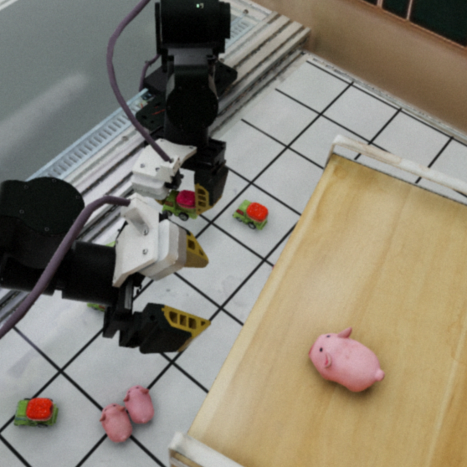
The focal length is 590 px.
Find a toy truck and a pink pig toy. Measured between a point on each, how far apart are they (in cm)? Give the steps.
Toy truck: at (29, 407), depth ≈ 68.5 cm
Pink pig toy: at (132, 400), depth ≈ 70.1 cm
Difference across the image ≈ 11.8 cm
Depth difference = 70.1 − 68.5 = 1.6 cm
Distance = √(difference across the image² + depth difference²) = √(11.8² + 1.6²) = 11.9 cm
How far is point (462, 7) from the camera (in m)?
0.936
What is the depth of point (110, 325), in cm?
54.8
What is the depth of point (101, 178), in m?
0.941
